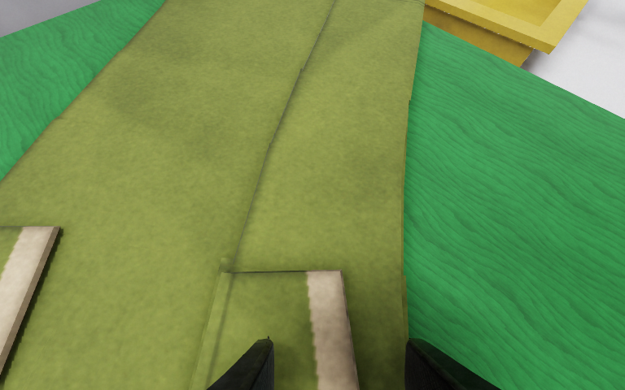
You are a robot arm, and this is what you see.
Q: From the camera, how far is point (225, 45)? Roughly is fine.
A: Around 22 centimeters.
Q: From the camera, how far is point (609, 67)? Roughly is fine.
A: Around 33 centimeters.
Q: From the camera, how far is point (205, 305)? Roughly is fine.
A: Around 12 centimeters.
